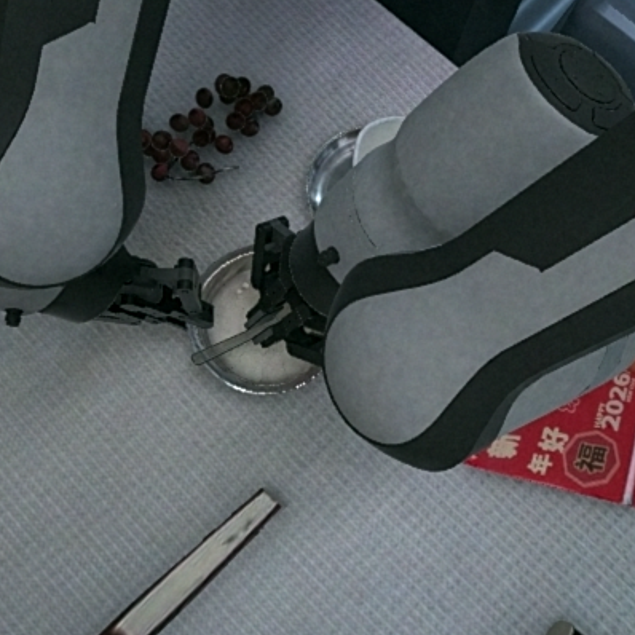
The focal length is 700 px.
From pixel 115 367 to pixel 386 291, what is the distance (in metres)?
0.399

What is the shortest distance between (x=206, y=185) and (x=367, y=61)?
21.5cm

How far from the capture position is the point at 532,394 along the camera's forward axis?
29.7cm

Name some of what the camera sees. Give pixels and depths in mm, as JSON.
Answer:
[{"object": "steel bowl", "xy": [283, 386], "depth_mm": 590}, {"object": "long dark red box", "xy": [182, 584], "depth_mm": 543}, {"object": "dark red grapes", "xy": [205, 134], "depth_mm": 671}]

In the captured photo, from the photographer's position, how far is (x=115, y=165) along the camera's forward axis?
1.000 ft

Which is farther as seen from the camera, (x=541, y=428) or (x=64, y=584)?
(x=541, y=428)

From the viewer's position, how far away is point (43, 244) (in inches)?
11.84

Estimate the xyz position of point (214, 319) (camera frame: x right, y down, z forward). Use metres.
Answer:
(-0.092, 0.003, 0.626)

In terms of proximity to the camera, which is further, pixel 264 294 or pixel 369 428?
pixel 264 294

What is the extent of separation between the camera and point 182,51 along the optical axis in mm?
728

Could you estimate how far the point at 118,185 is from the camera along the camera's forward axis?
312 mm

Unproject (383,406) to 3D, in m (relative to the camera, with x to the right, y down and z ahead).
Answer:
(0.028, 0.037, 0.292)

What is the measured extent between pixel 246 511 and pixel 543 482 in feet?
0.839

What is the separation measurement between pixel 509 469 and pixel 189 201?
0.385 m

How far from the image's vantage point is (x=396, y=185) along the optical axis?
0.379 metres

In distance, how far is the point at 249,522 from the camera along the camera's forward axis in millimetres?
561

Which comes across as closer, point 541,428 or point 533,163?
point 533,163

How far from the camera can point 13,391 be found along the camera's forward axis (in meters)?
0.613
